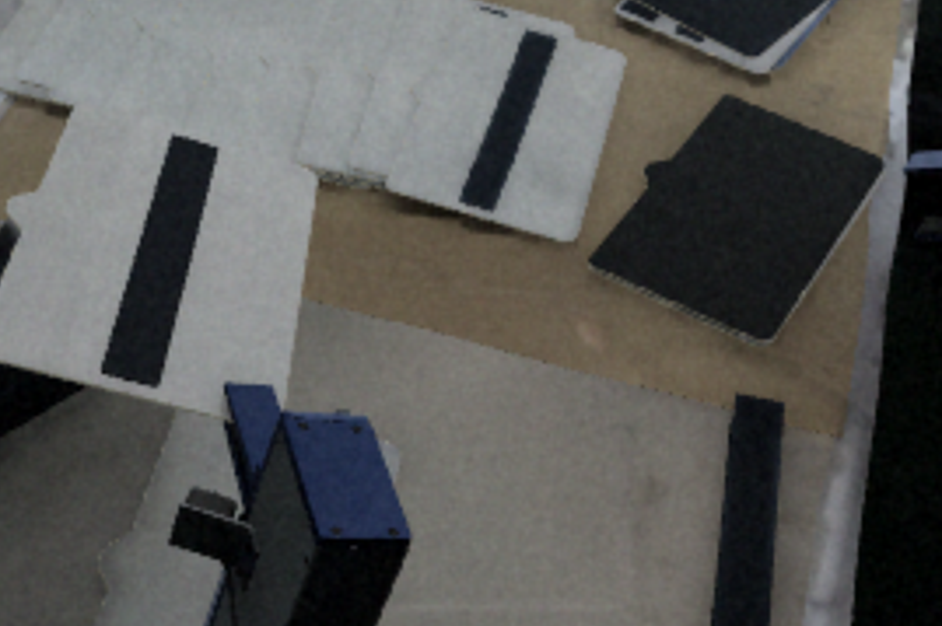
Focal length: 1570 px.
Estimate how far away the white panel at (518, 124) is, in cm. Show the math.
Physical size ≈ 17.2 cm
Edges: (410, 93), (601, 149)
Apparent size = √((601 - 410)² + (149 - 93)²) = 199 px
Distance from the camera = focal length × physical size / apparent size = 1570 × 17.2 / 199 = 135.7 cm
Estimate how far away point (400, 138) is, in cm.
131.3
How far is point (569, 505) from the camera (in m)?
1.092
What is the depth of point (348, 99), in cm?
133.6
